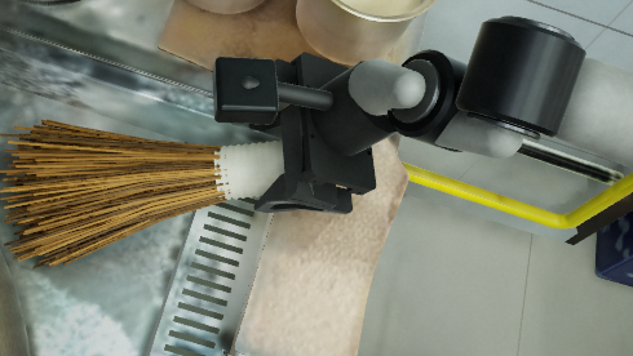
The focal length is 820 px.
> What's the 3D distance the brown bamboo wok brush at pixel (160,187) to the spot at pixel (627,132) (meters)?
0.349
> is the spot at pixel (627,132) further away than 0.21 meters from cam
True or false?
true
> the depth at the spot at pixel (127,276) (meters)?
0.688
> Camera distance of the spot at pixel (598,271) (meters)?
1.644
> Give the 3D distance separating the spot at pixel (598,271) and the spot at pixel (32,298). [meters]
1.268
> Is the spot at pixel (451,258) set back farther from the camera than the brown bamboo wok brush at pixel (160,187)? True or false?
true
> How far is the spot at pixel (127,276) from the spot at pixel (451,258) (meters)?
1.003
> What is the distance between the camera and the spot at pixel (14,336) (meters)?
0.616
